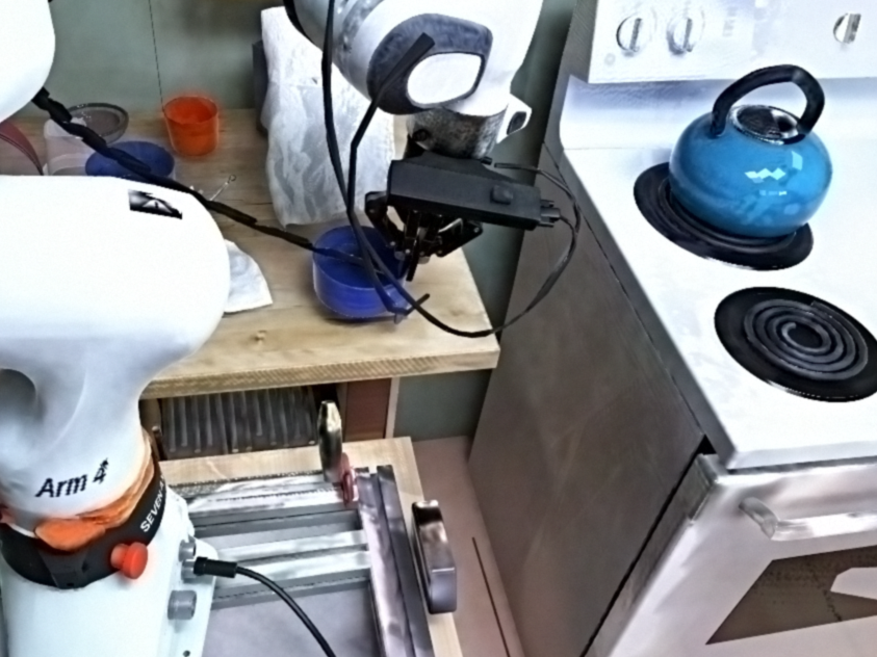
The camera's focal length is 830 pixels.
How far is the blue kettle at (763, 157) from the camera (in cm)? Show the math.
Actual span ≈ 19.5 cm
Edges: (713, 104), (816, 213)
Span in the image = √((816 - 713)² + (213 - 104)²) = 150 px
Depth = focal length × actual span / span in the image = 830 × 19.5 / 150 = 107.9 cm
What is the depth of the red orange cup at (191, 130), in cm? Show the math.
Actual span ≈ 8.8 cm
Edges: (189, 95), (194, 156)
Span in the image = √((194 - 189)² + (156 - 95)²) = 61 px
Depth = focal length × actual span / span in the image = 830 × 8.8 / 61 = 119.7 cm
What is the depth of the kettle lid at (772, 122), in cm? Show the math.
Actual span ≈ 7.3 cm
Edges: (736, 116), (795, 127)
Span in the image = √((795 - 736)² + (127 - 116)²) = 60 px
Depth = focal length × actual span / span in the image = 830 × 7.3 / 60 = 101.0 cm
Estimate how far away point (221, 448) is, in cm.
122.4
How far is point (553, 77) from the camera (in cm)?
132.7
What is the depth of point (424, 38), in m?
0.51
